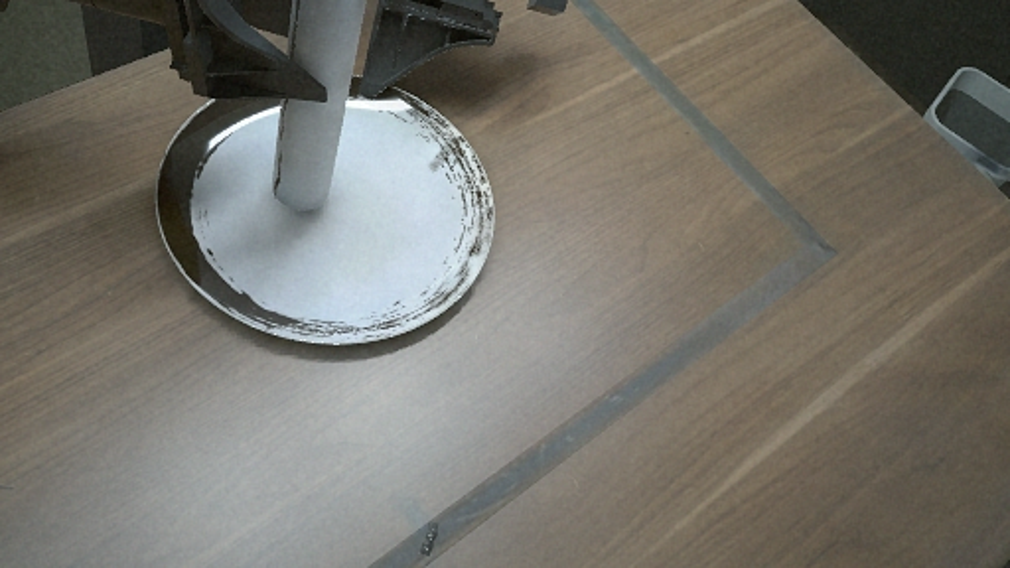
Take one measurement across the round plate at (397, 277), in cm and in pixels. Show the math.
Physical span ≈ 26.0 cm
Edges: (164, 242), (488, 187)
Apparent span = sqrt((488 - 164)^2 + (242 - 187)^2) = 329 px
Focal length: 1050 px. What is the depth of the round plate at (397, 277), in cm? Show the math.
Distance from the camera = focal length * physical span / apparent span = 1050 * 26.0 / 329 = 83.0 cm
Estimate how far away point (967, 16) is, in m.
2.156
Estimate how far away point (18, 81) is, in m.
1.891
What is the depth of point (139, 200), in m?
0.807
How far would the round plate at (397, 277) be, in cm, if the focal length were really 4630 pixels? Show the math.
Distance from the camera = focal length * physical span / apparent span = 4630 * 26.0 / 329 = 365.9 cm
